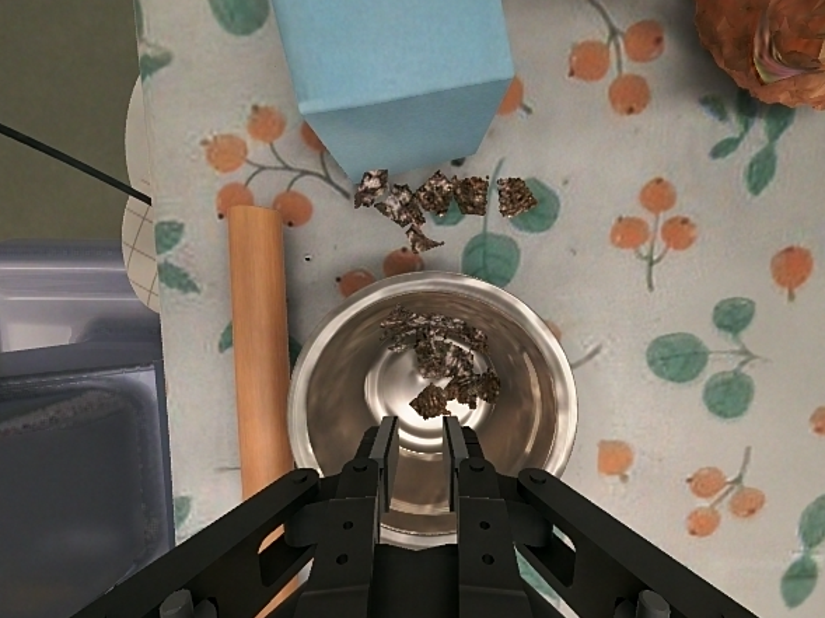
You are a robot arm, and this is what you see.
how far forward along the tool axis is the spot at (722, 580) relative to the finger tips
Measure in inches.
About 1.5 in along the axis.
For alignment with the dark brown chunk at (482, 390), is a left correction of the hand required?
no
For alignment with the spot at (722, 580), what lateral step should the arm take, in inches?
From here, 7.6 in right.
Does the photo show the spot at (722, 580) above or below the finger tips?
The spot at (722, 580) appears below the finger tips in the photo.
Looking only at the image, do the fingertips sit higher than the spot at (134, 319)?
No.
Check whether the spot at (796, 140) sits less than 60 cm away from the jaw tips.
yes
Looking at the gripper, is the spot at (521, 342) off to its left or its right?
The answer is right.
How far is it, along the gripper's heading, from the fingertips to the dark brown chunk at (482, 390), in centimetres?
About 3.9 cm, forward only.
